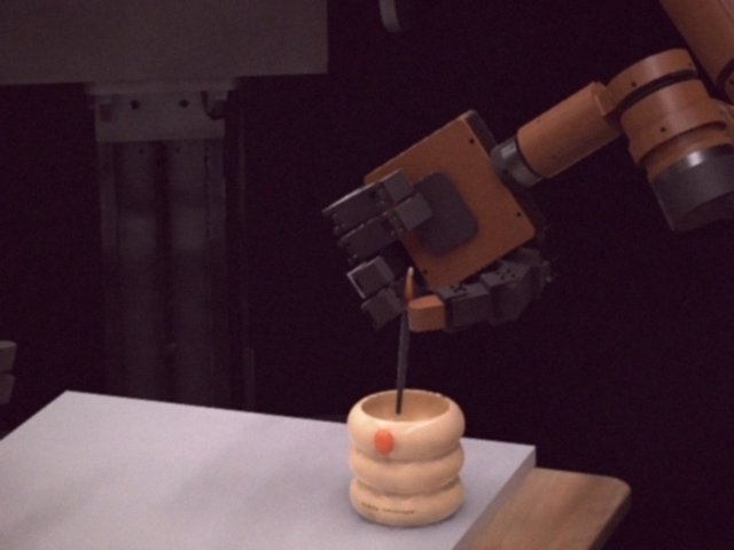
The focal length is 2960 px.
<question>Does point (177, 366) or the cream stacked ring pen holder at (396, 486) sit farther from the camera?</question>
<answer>point (177, 366)</answer>
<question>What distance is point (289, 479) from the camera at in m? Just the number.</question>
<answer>2.75</answer>
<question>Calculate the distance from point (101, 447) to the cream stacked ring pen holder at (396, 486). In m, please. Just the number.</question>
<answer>0.35</answer>
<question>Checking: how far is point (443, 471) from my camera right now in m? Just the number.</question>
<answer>2.63</answer>
